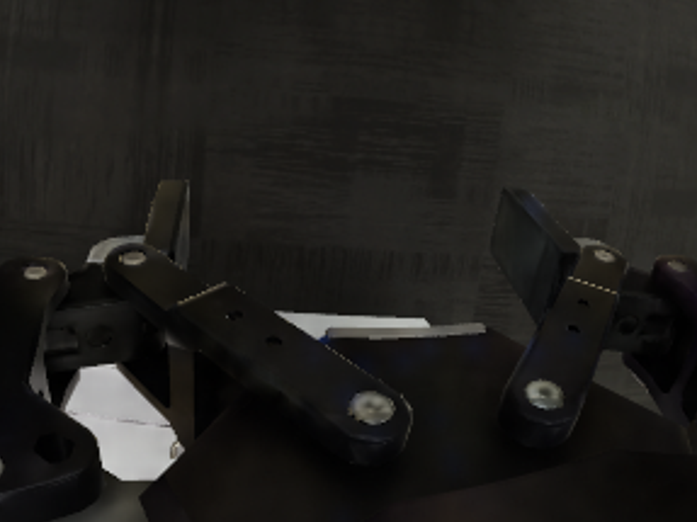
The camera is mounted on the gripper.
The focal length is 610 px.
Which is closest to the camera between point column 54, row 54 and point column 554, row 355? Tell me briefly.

That's point column 554, row 355.

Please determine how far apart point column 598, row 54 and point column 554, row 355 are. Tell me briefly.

About 132.3cm apart.

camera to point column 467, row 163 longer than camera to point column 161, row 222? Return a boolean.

true

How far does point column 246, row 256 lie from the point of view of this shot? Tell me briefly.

I'd estimate 121.6cm.

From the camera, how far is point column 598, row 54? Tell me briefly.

121.9cm from the camera.

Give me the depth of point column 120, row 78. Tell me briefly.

It's about 106.6cm away.

